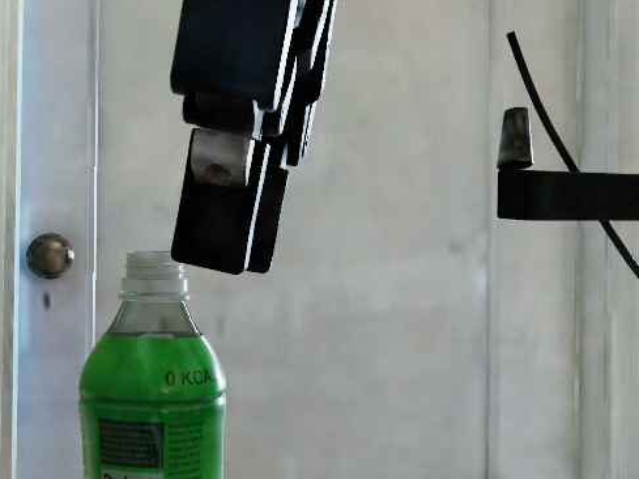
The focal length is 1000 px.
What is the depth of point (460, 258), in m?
1.324
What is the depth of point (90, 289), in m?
1.225
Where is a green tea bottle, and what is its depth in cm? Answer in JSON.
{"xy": [165, 391], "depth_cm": 41.3}
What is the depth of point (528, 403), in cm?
132.7
